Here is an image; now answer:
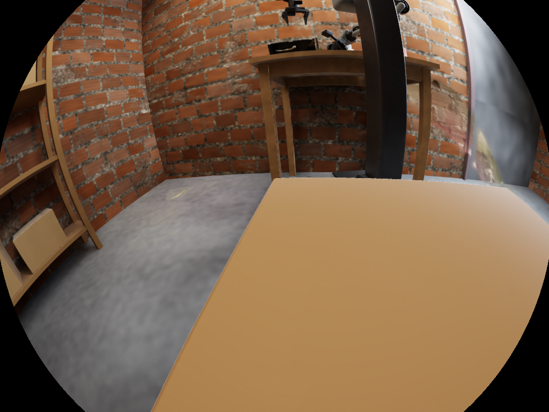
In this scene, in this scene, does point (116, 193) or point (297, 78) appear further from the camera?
point (116, 193)

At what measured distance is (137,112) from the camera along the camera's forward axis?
1329 mm

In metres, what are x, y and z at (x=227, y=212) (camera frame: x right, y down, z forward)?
(-0.268, 0.035, 1.067)

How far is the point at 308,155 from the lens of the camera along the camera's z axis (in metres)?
1.428

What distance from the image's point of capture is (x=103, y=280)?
2.008ft

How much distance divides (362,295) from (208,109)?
5.461ft

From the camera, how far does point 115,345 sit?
0.356m

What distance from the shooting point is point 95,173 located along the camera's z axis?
1004 millimetres

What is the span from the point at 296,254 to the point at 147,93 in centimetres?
213.3

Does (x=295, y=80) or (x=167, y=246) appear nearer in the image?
(x=167, y=246)

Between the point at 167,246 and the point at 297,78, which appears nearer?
the point at 167,246

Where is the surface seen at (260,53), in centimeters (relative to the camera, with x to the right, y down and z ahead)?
(-10.3, -110.8, 109.2)

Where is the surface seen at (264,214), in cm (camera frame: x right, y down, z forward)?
(-0.6, 0.6, 12.3)

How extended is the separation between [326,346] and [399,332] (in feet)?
0.085

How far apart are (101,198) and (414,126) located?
2.462 metres

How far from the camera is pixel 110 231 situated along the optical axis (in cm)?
100.0

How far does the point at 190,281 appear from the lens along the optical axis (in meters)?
0.634

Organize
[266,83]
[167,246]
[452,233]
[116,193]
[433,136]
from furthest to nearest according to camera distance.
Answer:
[116,193] > [433,136] > [167,246] > [266,83] > [452,233]

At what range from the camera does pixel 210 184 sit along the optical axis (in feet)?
4.932

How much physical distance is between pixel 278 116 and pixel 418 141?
0.970 metres

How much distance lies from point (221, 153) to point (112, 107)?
43.23 inches

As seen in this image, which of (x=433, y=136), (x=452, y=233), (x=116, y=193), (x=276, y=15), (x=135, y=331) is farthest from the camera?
(x=116, y=193)

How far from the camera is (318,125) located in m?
1.293
